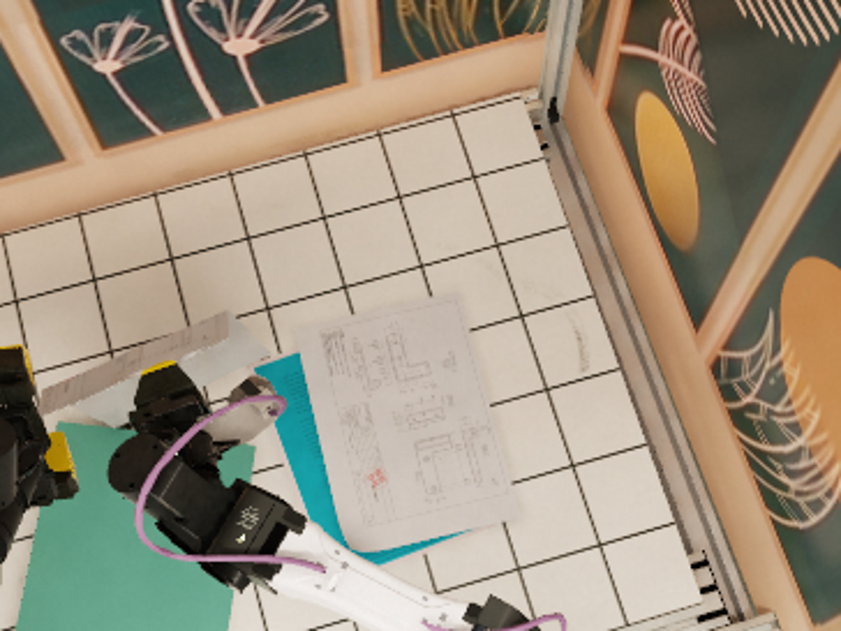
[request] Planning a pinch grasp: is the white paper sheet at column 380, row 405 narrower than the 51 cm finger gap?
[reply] Yes.
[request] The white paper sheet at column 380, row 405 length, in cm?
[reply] From one end to the other, the white paper sheet at column 380, row 405 is roughly 29 cm.
